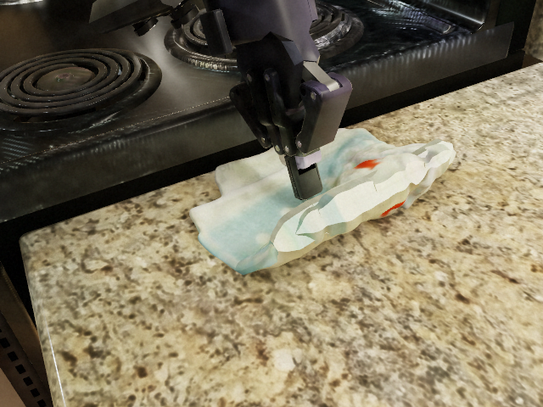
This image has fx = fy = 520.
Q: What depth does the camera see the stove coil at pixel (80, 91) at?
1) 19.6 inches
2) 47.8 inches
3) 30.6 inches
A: 1)
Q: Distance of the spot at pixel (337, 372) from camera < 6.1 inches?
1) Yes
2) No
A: 2)
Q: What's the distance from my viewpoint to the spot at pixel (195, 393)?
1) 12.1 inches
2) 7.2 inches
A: 1)
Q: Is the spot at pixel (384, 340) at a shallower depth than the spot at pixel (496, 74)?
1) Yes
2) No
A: 1)
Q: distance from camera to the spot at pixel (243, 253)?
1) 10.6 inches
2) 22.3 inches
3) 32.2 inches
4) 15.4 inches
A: 4)
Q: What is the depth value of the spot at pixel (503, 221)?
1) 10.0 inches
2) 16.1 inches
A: 2)
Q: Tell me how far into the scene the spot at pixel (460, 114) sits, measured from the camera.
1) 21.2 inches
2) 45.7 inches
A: 1)
